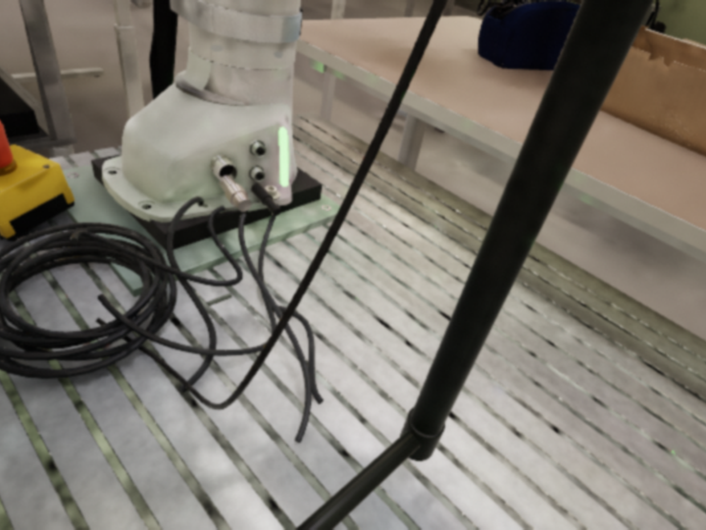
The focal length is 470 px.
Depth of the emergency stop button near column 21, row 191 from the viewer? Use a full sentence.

The camera sees the emergency stop button near column 21, row 191 at a depth of 45.6 cm.

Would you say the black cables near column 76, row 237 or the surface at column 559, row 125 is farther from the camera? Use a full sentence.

Measured from the camera, the farther of the black cables near column 76, row 237 and the surface at column 559, row 125 is the black cables near column 76, row 237.

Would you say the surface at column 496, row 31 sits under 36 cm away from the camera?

no

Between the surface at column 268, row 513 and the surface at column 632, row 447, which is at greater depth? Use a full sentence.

Of the surface at column 268, row 513 and the surface at column 632, row 447, the more remote from the camera is the surface at column 632, row 447.

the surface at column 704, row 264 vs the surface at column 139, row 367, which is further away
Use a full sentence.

Between the surface at column 704, row 264 and the surface at column 139, row 367, the greater distance from the camera belongs to the surface at column 704, row 264.

